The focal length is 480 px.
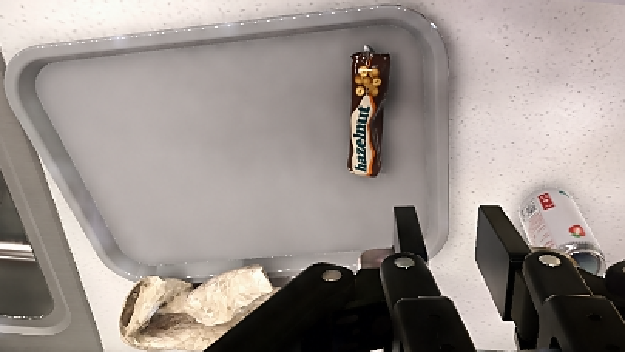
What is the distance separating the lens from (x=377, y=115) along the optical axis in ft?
1.512

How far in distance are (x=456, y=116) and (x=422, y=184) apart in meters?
0.084

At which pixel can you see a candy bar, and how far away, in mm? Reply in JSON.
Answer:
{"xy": [361, 139], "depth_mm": 458}

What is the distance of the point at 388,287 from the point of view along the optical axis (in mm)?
111

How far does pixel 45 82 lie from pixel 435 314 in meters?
0.497

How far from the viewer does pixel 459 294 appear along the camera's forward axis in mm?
606

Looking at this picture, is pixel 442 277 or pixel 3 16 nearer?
pixel 3 16

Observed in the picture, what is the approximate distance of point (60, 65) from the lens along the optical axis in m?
0.476

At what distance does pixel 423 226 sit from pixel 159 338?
13.58 inches

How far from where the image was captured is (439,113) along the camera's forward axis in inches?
17.63

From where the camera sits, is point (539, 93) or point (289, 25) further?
point (539, 93)

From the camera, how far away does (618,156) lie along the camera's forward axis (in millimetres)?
475

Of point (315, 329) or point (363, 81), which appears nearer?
point (315, 329)

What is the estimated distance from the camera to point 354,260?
0.571 m

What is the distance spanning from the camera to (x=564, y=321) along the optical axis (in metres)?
0.088

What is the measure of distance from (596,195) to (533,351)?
0.491 meters

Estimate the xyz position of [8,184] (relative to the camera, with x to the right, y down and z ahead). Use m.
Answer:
(-0.340, 0.010, 0.575)

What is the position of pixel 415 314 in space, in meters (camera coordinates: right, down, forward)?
(0.020, 0.027, 0.093)
